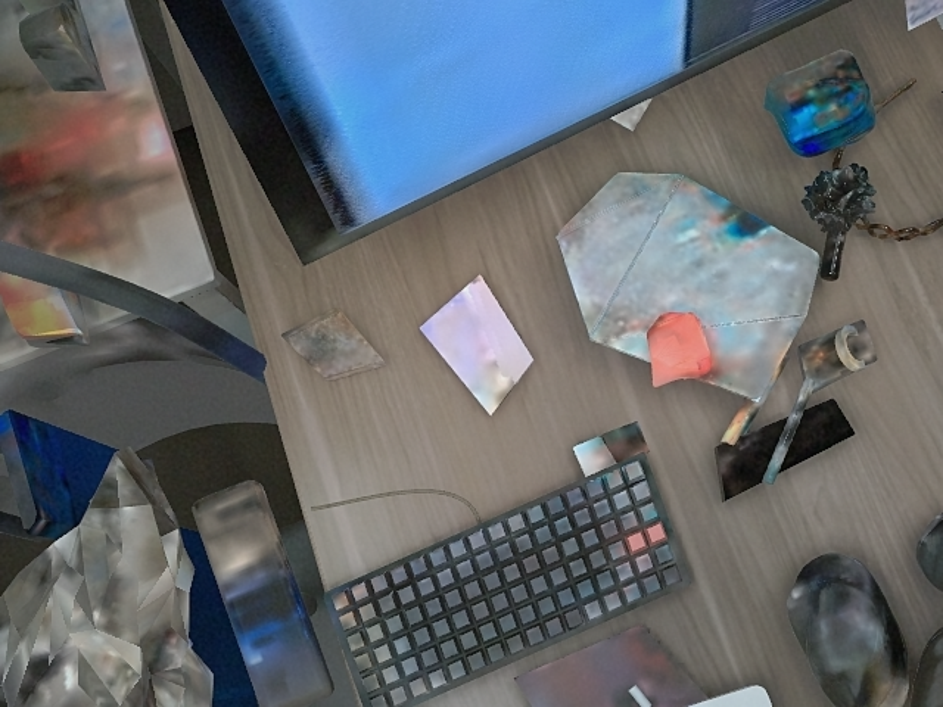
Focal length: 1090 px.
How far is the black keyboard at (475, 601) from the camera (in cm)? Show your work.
Real size ~ 31.0 cm
Edge pixels: (346, 659), (668, 517)
Apparent size = sqrt((668 - 346)**2 + (659 - 517)**2) = 352 px
Depth = focal length * real size / apparent size = 1090 * 31.0 / 352 = 96.0 cm
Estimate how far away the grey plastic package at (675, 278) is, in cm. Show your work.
Real size ~ 22.4 cm
Edge pixels: (570, 220), (790, 342)
Apparent size = sqrt((790 - 570)**2 + (342 - 220)**2) = 252 px
Depth = focal length * real size / apparent size = 1090 * 22.4 / 252 = 96.9 cm
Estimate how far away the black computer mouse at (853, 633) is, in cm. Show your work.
Real size ~ 7.9 cm
Edge pixels: (806, 656), (894, 615)
Apparent size = sqrt((894 - 806)**2 + (656 - 615)**2) = 97 px
Depth = focal length * real size / apparent size = 1090 * 7.9 / 97 = 88.8 cm
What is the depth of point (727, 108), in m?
1.059
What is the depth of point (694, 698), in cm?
93.2
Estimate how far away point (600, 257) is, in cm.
99.3
